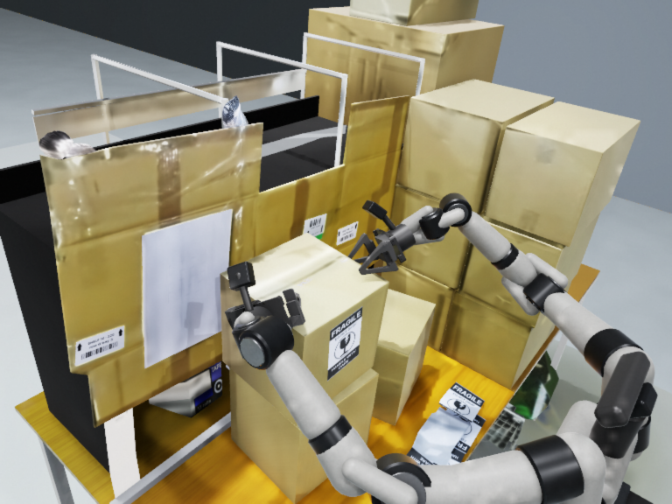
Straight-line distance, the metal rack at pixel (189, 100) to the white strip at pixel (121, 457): 3.0ft.
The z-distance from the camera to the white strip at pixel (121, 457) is 3.7ft.
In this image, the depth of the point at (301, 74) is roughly 5.8ft.
